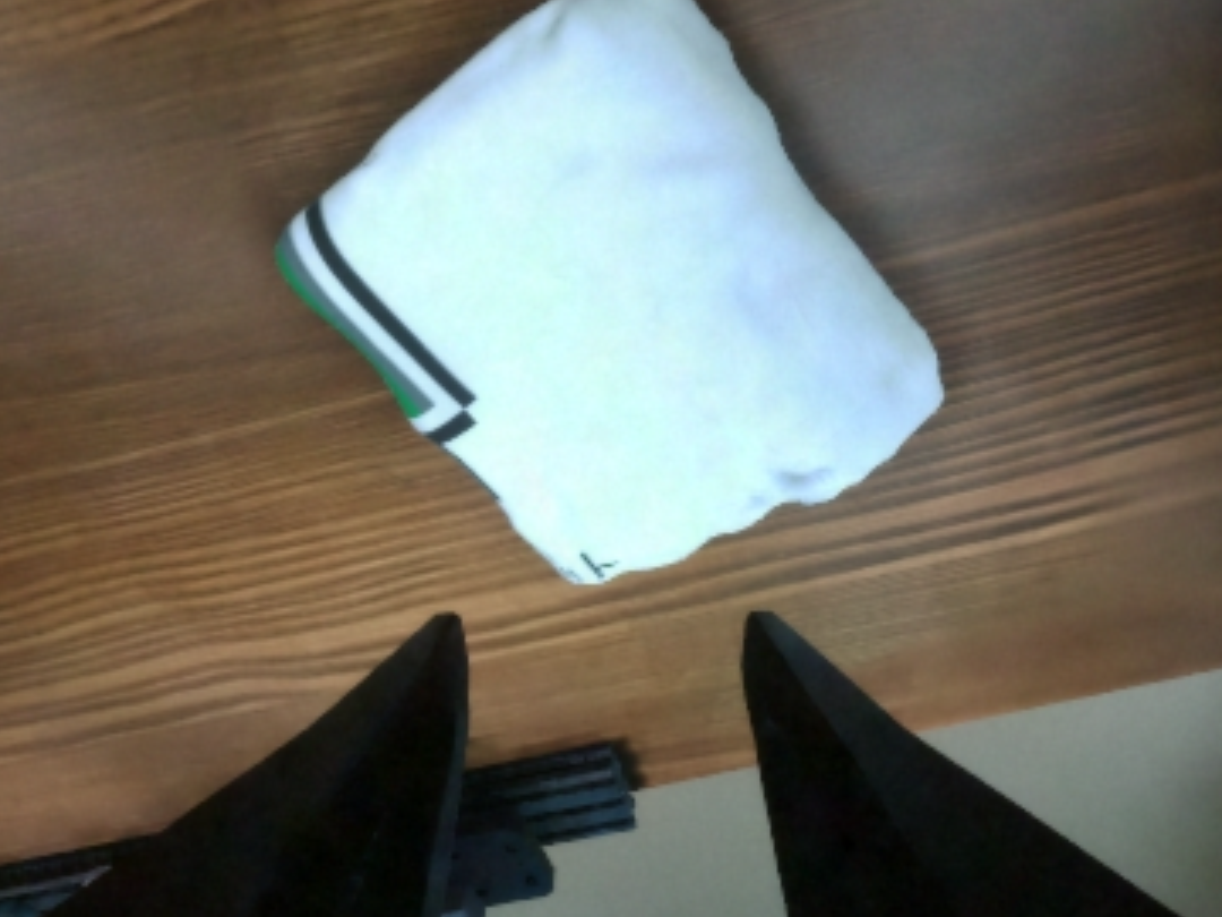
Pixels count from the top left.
the folded white cloth @ <514, 286> real width (mm)	142
depth at the folded white cloth @ <514, 286> (mm)	195
